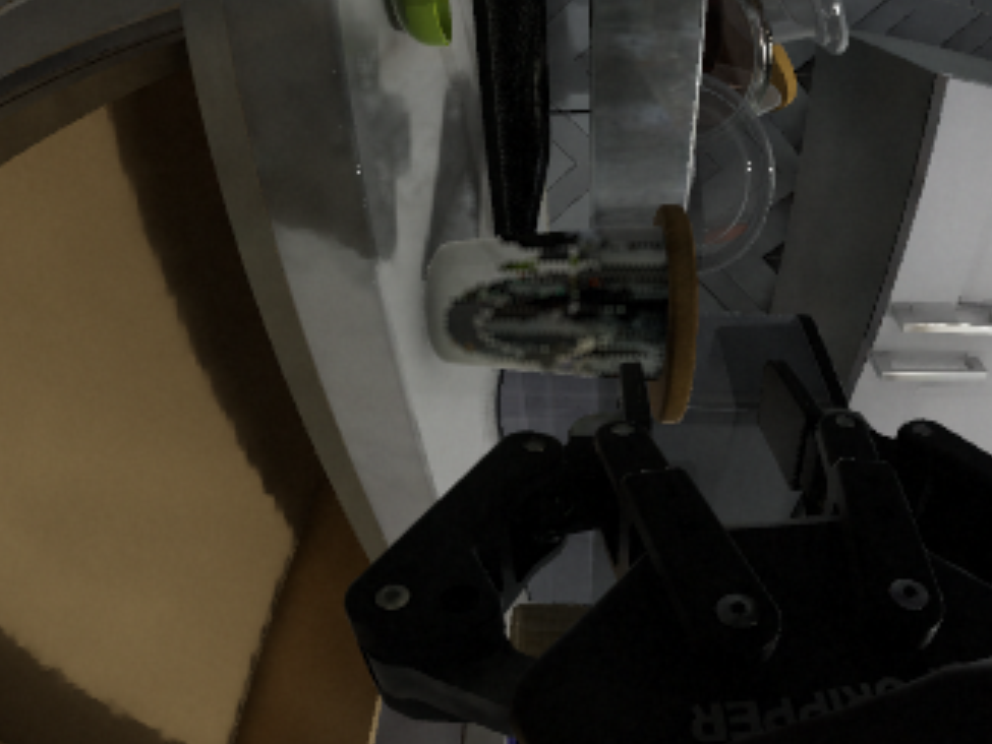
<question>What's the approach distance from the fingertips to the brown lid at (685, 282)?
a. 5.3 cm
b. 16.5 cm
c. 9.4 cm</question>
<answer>a.</answer>
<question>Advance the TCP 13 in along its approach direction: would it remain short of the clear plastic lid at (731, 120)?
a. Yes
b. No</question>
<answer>b.</answer>
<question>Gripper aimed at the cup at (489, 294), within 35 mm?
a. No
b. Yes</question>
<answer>a.</answer>
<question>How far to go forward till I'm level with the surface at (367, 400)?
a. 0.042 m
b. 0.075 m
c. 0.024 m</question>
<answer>a.</answer>
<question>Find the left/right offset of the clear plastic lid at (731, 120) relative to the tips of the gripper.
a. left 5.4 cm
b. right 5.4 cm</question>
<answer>b.</answer>
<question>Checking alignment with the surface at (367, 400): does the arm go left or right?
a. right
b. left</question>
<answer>b.</answer>
